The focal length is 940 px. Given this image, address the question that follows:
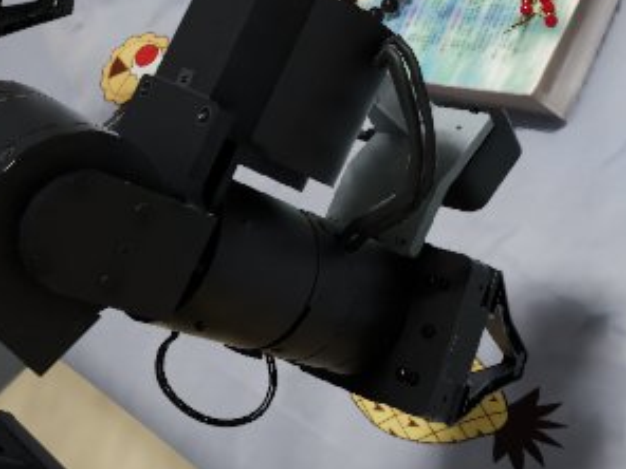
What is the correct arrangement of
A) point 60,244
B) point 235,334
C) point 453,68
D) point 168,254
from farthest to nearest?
point 453,68 > point 235,334 > point 168,254 > point 60,244

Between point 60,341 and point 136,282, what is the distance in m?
0.03

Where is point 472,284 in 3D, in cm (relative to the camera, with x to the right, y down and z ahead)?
(6.2, 1.9, 36.2)

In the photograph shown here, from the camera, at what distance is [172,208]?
272 millimetres

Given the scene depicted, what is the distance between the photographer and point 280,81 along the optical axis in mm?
306

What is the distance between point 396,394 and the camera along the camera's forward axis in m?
0.37

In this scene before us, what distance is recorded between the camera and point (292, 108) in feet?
1.01

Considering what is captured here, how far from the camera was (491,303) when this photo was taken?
1.300 ft

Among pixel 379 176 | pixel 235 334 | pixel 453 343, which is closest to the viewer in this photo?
pixel 235 334

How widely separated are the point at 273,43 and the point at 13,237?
0.339ft

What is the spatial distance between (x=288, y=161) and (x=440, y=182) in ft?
0.28

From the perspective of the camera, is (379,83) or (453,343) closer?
(379,83)

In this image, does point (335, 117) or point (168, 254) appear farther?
point (335, 117)

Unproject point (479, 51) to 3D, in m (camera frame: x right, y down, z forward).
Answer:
(0.117, -0.129, 0.651)

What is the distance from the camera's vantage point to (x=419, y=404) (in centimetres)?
35.9

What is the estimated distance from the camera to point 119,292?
27.1cm

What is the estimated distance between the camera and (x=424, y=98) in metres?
0.31

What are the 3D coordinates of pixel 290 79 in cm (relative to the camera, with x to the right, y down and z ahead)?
(-0.7, -5.1, 30.6)

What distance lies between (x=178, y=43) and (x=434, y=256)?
13.3 centimetres

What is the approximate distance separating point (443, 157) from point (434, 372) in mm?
87

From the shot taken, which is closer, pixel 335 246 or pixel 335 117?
pixel 335 117

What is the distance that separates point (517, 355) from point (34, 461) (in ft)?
1.69

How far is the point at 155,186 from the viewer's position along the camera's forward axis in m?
0.27
